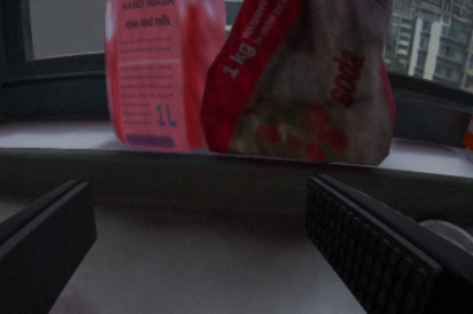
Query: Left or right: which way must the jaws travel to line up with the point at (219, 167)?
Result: Relative to the gripper, the point at (219, 167) is on the right.
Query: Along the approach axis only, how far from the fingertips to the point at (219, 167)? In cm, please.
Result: To be level with the point at (219, 167), the gripper must still advance 14.6 centimeters.
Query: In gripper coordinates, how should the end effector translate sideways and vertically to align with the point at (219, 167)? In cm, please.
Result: The alignment correction needed for the point at (219, 167) in gripper coordinates is 1.9 centimeters to the right and 2.0 centimeters down.
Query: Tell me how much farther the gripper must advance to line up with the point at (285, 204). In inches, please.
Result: The approach-axis offset between the TCP and the point at (285, 204) is 5.7 inches.
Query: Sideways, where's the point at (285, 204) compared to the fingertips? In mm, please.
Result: The TCP must translate sideways to align with the point at (285, 204), by 78 millimeters to the right.
